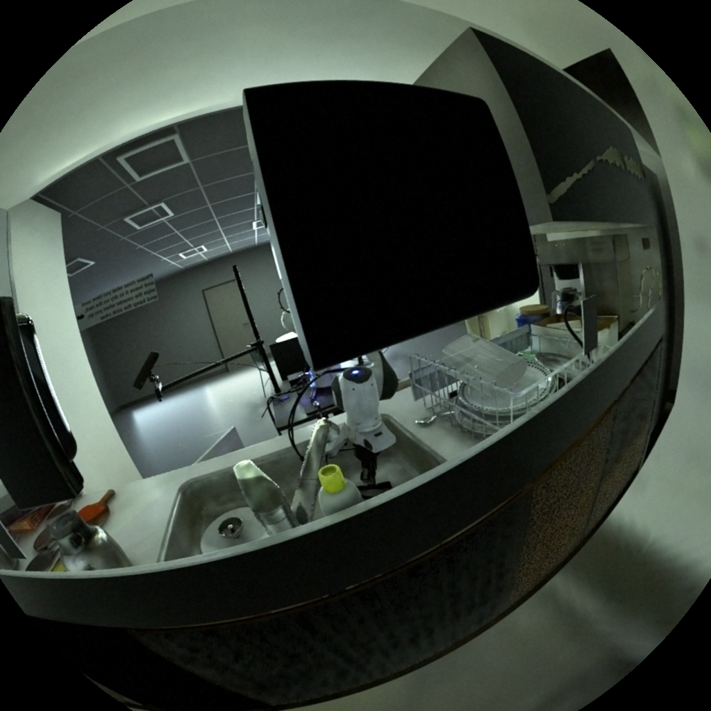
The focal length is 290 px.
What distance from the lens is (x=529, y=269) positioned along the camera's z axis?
0.375 meters

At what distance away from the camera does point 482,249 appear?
340 millimetres

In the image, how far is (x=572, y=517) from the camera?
2.098ft

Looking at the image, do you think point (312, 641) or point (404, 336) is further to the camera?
point (312, 641)

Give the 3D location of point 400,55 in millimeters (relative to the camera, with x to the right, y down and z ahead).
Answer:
(153, -1010, 588)

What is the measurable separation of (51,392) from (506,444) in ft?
2.361

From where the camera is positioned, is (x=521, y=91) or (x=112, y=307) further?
(x=521, y=91)

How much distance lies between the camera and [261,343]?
1.481m

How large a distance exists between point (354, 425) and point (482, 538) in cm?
38.8

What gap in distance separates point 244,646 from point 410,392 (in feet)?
3.037

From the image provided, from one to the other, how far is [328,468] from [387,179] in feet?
1.253

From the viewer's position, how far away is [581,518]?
0.704m

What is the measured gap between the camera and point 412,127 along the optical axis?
28.2 cm

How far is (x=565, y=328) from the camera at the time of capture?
909 millimetres

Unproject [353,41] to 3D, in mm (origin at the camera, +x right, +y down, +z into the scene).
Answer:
(-7, -869, 457)

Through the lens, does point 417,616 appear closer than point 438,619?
Yes

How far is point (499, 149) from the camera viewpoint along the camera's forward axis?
1.077 feet
